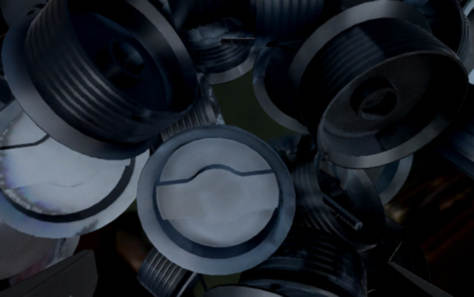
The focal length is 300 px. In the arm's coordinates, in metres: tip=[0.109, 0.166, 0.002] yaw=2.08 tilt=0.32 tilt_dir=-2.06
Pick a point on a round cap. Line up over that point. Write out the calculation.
Round cap: pixel (122, 61)
Going straight down, the gripper lands at: (256, 216)
Error right in the image ~ -0.064 m
Error up in the image ~ 0.076 m
Image right, in the arm's axes = (cos(yaw), sin(yaw)) = (cos(2.08), sin(2.08)) = (-0.487, 0.873)
Image up, in the arm's axes = (-sin(yaw), cos(yaw)) = (-0.873, -0.487)
Move = error right * image right + error up * image up = -0.064 * (-0.487, 0.873) + 0.076 * (-0.873, -0.487) = (-0.035, -0.093) m
New position = tip + move = (0.109, 0.166) + (-0.035, -0.093) = (0.074, 0.073) m
Distance to move = sqrt((-0.035)**2 + (-0.093)**2) = 0.099 m
Lined up to begin with (within 0.02 m)? 0.099 >= 0.02, so no
